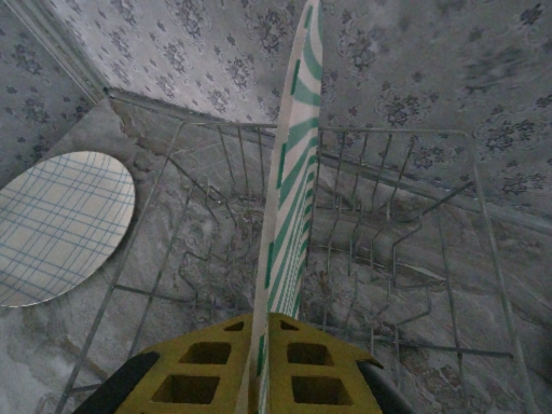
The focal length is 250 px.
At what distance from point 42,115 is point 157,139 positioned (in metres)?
0.248

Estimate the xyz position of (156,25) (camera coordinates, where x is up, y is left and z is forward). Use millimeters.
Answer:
(258, 169, 356)

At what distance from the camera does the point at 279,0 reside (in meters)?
0.261

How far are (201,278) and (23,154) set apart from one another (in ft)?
1.495

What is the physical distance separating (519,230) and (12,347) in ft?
2.176

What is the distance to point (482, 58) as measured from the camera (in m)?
0.231

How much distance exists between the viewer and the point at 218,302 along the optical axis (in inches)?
12.49

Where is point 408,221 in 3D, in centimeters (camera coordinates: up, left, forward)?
(-2.0, -17.9, 33.9)

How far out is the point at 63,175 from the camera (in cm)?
42.8

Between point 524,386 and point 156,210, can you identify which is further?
point 156,210

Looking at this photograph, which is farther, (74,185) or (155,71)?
(155,71)

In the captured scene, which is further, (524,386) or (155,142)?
(155,142)

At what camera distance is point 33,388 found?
11.47 inches

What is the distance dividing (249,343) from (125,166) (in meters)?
0.456

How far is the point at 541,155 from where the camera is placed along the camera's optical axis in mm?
282

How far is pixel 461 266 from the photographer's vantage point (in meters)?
0.312

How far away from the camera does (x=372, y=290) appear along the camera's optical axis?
30.8cm
